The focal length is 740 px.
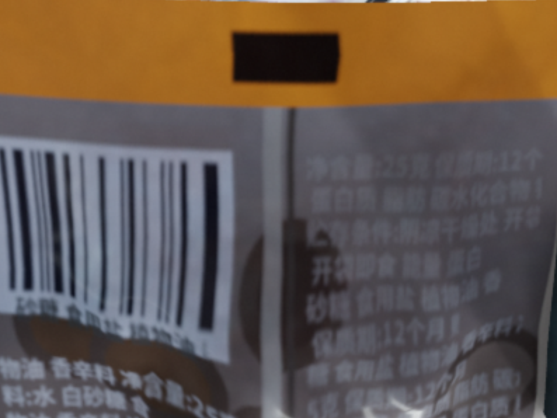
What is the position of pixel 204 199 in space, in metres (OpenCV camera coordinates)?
(-0.008, -0.001, 0.075)

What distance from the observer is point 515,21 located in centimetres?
7.7

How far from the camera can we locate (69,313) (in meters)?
0.080

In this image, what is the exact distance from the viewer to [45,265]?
80mm

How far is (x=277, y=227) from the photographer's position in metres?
0.076

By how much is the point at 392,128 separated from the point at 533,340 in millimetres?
30

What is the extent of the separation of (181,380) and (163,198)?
0.019m

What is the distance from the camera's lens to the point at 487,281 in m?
0.080

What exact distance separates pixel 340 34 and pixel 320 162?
0.043 ft

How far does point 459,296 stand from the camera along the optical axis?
77mm

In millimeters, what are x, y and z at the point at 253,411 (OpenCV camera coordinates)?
(-2, 19, 72)

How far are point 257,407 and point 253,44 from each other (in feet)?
0.116

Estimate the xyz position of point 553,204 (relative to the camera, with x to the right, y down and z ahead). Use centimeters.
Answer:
(3.0, -0.1, 8.0)

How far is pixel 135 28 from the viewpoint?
0.074 meters

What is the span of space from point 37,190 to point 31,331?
15 millimetres

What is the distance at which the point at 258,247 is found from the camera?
0.246 feet

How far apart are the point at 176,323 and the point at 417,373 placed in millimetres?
25

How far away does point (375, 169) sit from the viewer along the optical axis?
77 mm
